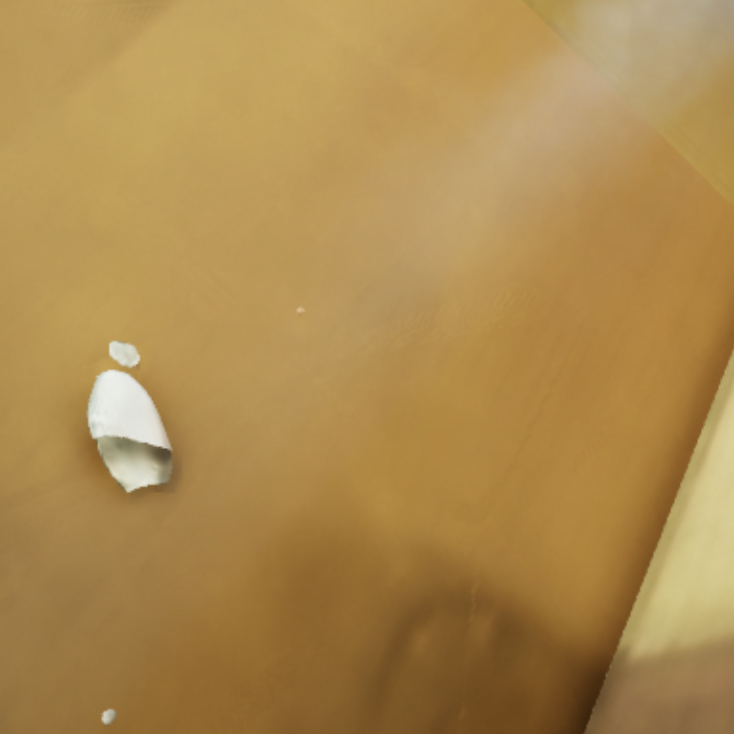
When you look at this picture and think about how far things are from the camera, which would you say is nearer, the point at x=144, y=621 or the point at x=378, y=263?

point at x=144, y=621

At what distance from the camera does the point at x=554, y=303 appear in metres? Digits only.

0.284

Which of the point at x=83, y=623 or the point at x=409, y=541 is the shorter distance from the camera?

point at x=83, y=623

What is the distance between the camera and the white fragment at x=133, y=422 in metres? Digits only.

0.208

